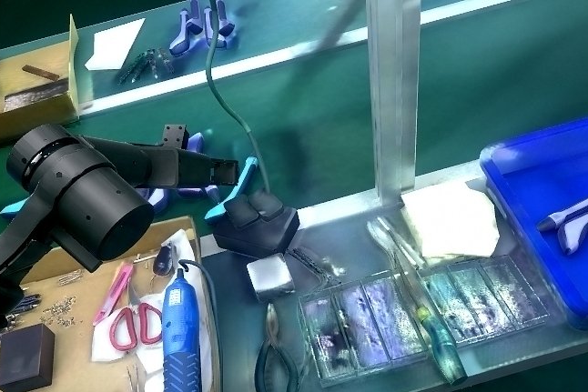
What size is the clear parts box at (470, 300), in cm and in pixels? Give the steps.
Physical size ≈ 12.5 cm
Edges: (433, 312), (528, 282)
Size in the image = √((528 − 433)² + (312 − 282)²) = 100 px
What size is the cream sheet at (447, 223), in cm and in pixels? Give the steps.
Physical size ≈ 11.0 cm
Edges: (417, 230), (494, 214)
Size in the image = √((494 − 417)² + (230 − 214)²) = 79 px
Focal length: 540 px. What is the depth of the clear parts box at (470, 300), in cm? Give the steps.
Depth = focal length × physical size ÷ size in the image = 540 × 12.5 ÷ 100 = 67.5 cm
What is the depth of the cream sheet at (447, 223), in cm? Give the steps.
Depth = focal length × physical size ÷ size in the image = 540 × 11.0 ÷ 79 = 75.2 cm
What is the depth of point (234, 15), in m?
1.200
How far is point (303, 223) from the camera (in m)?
0.820
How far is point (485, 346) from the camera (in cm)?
66.4
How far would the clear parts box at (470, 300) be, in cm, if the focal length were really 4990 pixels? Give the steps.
Depth = focal length × physical size ÷ size in the image = 4990 × 12.5 ÷ 100 = 623.8 cm
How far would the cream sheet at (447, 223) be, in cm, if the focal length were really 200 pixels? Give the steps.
Depth = focal length × physical size ÷ size in the image = 200 × 11.0 ÷ 79 = 27.8 cm
